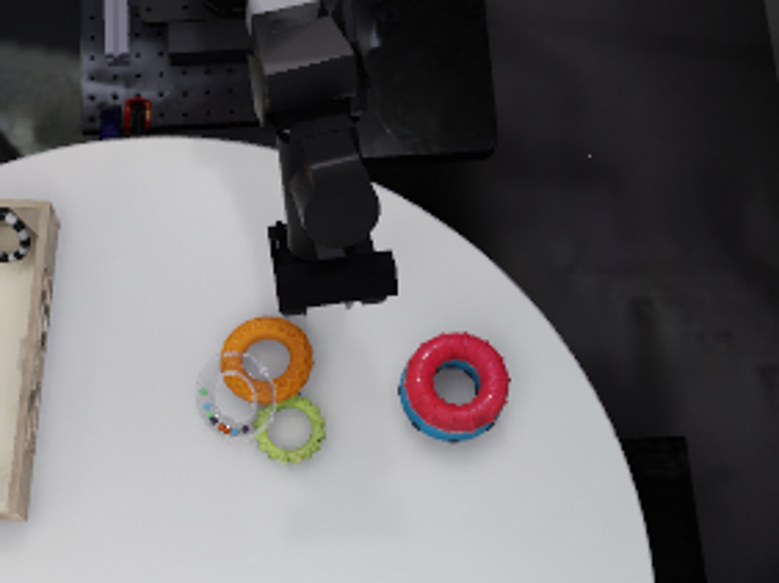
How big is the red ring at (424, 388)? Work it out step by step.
Actual size: about 9.2 cm
Edges: (411, 405), (502, 359)
Size in pixels = sqrt((502 - 411)^2 + (405 - 359)^2) = 102 px
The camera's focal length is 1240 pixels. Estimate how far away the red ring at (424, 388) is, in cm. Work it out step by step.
Depth = focal length * actual size / size in pixels = 1240 * 9.2 / 102 = 111.8 cm
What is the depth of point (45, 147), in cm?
137.1
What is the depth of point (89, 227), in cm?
122.7
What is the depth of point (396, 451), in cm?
116.0
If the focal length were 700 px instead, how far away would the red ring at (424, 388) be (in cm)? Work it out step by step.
Depth = focal length * actual size / size in pixels = 700 * 9.2 / 102 = 63.1 cm
